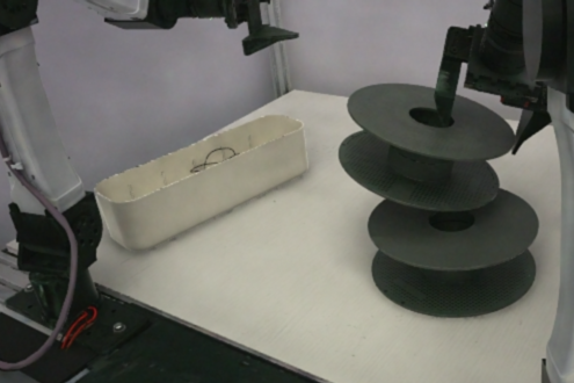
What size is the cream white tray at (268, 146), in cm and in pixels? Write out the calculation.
Physical size ≈ 32.8 cm
Edges: (105, 222), (306, 143)
Apparent size = √((306 − 105)² + (222 − 143)²) = 216 px
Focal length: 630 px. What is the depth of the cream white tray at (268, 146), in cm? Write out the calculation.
Distance from the camera = focal length × physical size / apparent size = 630 × 32.8 / 216 = 95.7 cm
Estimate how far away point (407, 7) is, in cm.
123.9
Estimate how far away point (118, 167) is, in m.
1.174
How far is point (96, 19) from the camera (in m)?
1.076
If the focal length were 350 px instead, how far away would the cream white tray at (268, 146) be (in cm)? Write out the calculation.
Distance from the camera = focal length × physical size / apparent size = 350 × 32.8 / 216 = 53.1 cm
